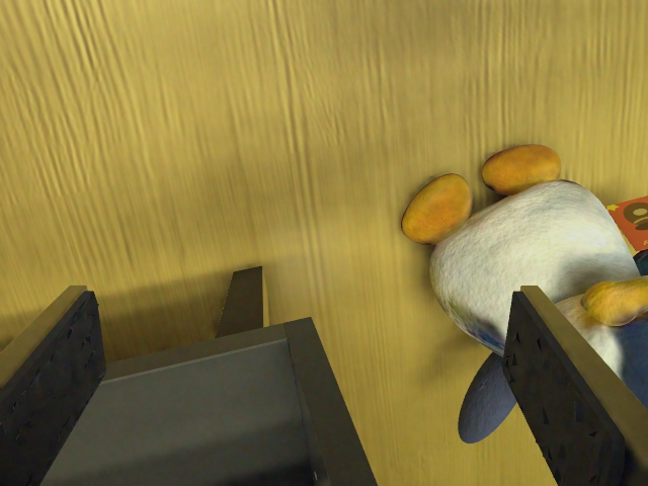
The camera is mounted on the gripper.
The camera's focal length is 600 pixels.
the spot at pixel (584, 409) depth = 3.9 in.
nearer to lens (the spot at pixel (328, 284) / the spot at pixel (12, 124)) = The spot at pixel (12, 124).
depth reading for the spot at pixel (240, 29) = 14.2 in.
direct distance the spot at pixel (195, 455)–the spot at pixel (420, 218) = 8.3 in.
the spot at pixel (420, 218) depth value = 16.3 in.
